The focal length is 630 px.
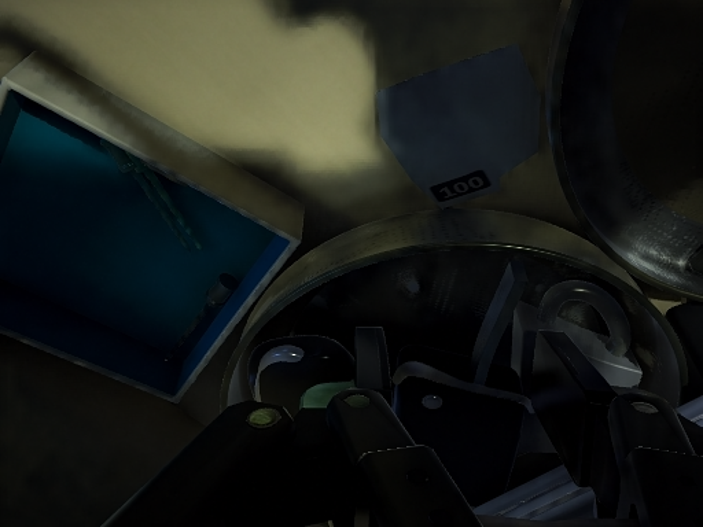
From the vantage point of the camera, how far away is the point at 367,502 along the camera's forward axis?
0.093 metres

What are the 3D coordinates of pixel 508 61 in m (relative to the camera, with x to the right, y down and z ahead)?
(0.034, -0.044, 0.136)

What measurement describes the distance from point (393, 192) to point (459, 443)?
0.249ft

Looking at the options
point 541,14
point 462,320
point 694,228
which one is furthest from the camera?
point 462,320

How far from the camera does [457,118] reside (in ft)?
0.475

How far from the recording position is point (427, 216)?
152 mm

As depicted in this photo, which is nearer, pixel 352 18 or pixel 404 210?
pixel 352 18

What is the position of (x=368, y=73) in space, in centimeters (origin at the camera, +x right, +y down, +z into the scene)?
(0.4, -4.2, 14.0)

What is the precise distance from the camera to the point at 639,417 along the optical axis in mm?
115

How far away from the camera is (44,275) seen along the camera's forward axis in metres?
0.175

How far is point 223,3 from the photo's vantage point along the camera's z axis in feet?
0.431

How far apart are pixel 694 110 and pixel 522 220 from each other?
0.146 feet

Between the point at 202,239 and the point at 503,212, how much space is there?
7.8cm

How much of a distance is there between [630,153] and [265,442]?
108mm

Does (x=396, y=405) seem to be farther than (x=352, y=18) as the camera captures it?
Yes

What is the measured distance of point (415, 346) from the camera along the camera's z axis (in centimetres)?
17.1

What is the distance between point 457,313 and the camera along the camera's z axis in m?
0.181
